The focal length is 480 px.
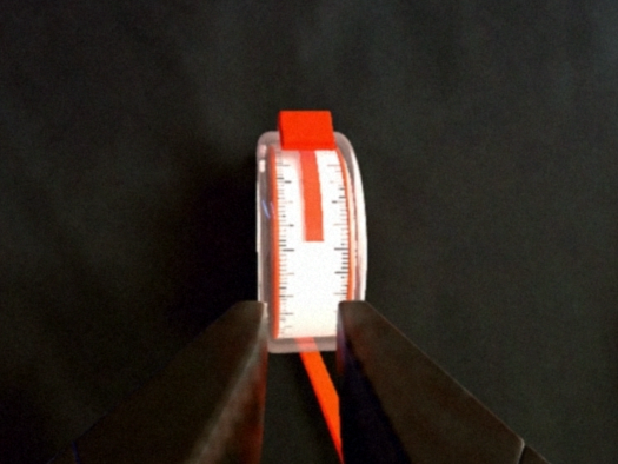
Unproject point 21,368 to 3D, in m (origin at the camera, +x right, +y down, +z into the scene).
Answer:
(-0.088, 0.042, 0.147)

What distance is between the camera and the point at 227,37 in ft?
0.544

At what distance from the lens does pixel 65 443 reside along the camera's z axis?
0.149m

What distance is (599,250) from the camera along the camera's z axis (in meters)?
0.198

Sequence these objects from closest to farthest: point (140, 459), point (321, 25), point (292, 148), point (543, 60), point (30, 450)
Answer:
1. point (140, 459)
2. point (292, 148)
3. point (30, 450)
4. point (321, 25)
5. point (543, 60)

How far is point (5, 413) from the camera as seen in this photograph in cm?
14.6

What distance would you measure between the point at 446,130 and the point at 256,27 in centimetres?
8.0

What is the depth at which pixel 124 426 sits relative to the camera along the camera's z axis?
41 mm

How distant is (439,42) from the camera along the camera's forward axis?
185mm

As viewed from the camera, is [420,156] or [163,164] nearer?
[163,164]

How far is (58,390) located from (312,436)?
0.275 ft

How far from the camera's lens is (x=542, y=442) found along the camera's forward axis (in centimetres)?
18.8

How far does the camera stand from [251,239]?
0.541ft

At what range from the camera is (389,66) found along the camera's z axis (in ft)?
0.590

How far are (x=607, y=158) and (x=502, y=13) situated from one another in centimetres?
7.5

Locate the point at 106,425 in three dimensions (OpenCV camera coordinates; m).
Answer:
(-0.017, 0.016, 0.041)

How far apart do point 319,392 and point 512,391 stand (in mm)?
81

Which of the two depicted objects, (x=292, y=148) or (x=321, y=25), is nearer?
(x=292, y=148)

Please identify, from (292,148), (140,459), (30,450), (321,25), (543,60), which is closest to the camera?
(140,459)

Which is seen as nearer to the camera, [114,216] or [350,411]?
[350,411]

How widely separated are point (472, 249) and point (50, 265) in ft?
0.486

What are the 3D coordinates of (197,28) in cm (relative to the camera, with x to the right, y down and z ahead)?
(-3.8, -6.9, 16.3)

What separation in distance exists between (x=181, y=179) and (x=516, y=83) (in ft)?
0.447
